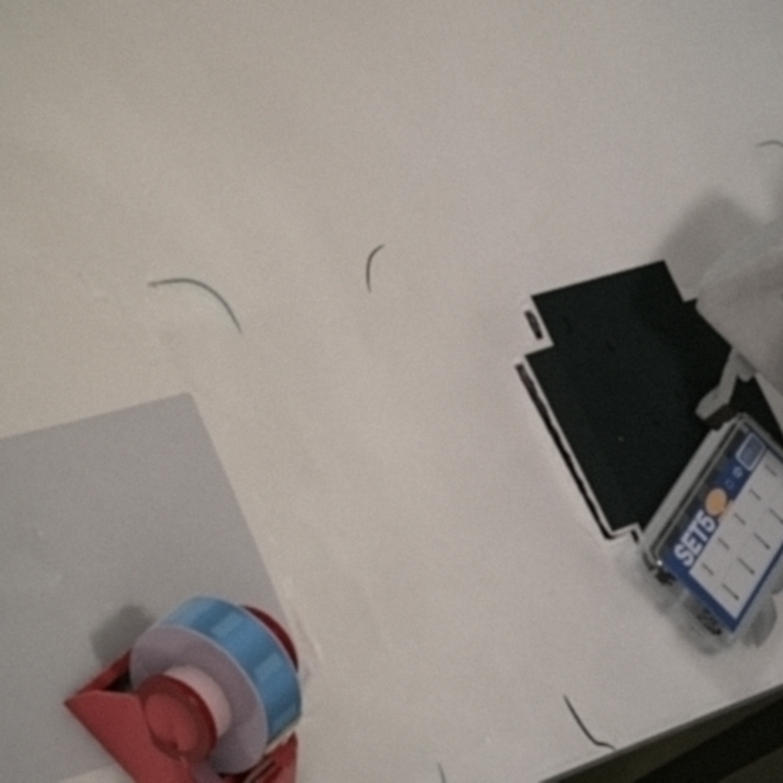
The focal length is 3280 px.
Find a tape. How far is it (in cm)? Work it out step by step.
Pixel: (230, 702)
Edge pixels: (79, 689), (300, 689)
Size in pixels = 300 - 79 = 221 px
True size ≈ 10.0 cm
Depth = focal length × true size / size in pixels = 3280 × 10.0 / 221 = 148.4 cm
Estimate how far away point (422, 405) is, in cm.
161.5
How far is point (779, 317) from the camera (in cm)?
165.8
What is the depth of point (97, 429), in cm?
149.2
